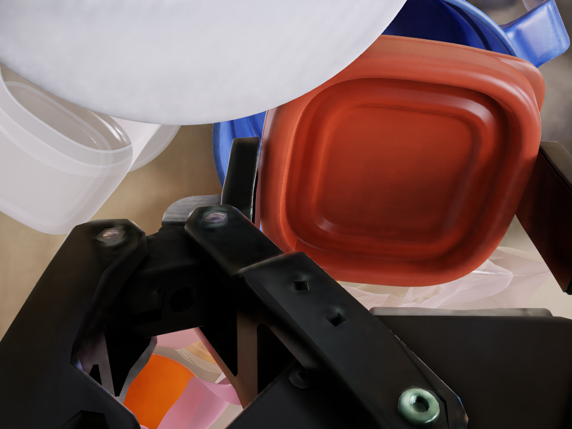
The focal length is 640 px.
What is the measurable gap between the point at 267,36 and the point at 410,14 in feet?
0.49

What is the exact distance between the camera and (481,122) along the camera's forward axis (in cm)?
15.3

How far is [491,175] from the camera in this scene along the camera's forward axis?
6.41 inches

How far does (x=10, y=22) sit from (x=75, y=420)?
0.206 feet

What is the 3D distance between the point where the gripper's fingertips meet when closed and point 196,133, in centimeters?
11.5

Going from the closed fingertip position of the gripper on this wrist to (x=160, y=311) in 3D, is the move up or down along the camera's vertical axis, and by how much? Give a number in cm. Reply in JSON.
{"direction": "down", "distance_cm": 3.2}

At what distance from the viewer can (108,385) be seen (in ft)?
0.34

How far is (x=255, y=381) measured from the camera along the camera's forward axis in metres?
0.11

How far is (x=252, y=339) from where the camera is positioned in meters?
0.10

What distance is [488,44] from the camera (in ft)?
0.72

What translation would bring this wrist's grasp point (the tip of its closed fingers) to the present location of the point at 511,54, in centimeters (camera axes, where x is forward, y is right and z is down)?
(2.5, 4.3, -3.5)

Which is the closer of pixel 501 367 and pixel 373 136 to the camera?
pixel 501 367

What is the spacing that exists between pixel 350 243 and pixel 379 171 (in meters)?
0.02

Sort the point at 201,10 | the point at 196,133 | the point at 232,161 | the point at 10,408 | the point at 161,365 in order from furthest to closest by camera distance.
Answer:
the point at 161,365
the point at 196,133
the point at 232,161
the point at 201,10
the point at 10,408

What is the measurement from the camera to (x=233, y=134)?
23.6cm

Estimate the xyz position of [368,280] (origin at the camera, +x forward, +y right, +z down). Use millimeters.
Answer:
(175, 23, 18)

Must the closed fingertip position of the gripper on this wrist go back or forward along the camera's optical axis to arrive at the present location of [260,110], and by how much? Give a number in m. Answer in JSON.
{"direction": "back", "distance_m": 0.062}

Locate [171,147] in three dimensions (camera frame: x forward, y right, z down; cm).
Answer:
(27.0, -4.8, -2.8)

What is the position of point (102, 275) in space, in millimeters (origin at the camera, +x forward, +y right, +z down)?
(103, -30, 10)

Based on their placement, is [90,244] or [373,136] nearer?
[90,244]

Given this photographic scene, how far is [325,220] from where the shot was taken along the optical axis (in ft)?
0.56

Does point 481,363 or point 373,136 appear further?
point 373,136

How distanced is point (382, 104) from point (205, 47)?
0.06 m

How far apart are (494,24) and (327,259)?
0.09 m

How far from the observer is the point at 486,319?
10.0cm

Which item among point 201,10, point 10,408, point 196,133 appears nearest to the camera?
point 10,408

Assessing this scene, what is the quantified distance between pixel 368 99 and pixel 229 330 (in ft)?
0.20
